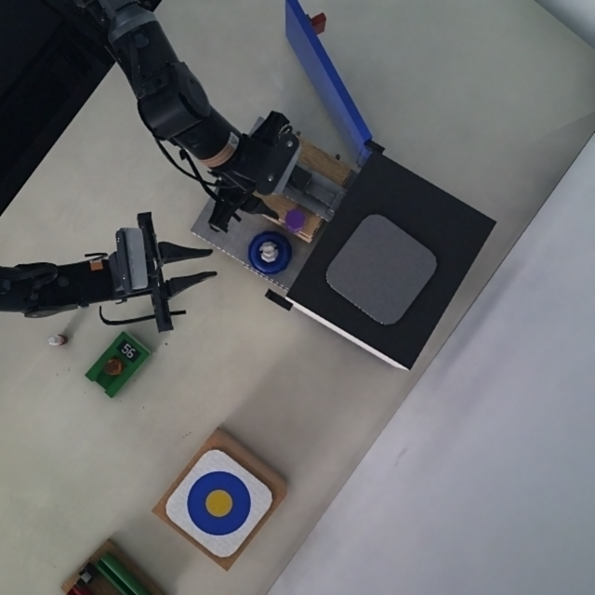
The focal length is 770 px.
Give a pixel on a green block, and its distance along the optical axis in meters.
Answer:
(130, 348), 1.196 meters

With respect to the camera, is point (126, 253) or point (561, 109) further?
point (561, 109)

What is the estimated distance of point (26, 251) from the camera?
1.235 metres

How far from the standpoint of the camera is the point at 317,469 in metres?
1.221

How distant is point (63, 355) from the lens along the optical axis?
4.024 ft

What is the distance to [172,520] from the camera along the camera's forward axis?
1.108 meters

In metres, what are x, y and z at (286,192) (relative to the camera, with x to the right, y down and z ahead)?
(-0.016, -0.153, 1.127)

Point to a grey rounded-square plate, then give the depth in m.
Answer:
[368, 259], 1.063 m

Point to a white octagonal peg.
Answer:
[279,252]

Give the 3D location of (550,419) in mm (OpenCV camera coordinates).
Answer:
(201, 97, 612)

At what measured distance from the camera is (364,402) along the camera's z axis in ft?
4.027

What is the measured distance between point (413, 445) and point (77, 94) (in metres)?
1.213

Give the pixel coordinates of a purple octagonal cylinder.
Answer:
(297, 224)

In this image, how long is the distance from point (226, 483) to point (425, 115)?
2.167 ft

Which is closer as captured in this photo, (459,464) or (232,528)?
(459,464)

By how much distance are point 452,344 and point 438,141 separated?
0.334 meters

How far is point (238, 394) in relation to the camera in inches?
48.27

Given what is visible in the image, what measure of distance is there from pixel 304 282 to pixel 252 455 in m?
0.314

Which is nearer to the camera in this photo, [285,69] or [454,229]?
[454,229]

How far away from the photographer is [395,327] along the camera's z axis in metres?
1.062

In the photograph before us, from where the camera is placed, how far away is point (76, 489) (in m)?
1.216

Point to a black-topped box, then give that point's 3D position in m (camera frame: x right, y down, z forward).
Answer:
(414, 199), at (0.162, -0.137, 1.071)
